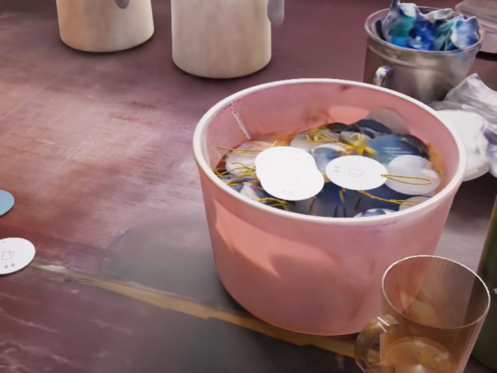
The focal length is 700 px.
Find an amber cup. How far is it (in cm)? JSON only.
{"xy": [446, 310], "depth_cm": 55.1}
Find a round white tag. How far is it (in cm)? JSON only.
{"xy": [290, 156], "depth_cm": 60.4}
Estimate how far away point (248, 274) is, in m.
0.562
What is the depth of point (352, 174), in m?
0.588
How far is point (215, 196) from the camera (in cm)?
54.2
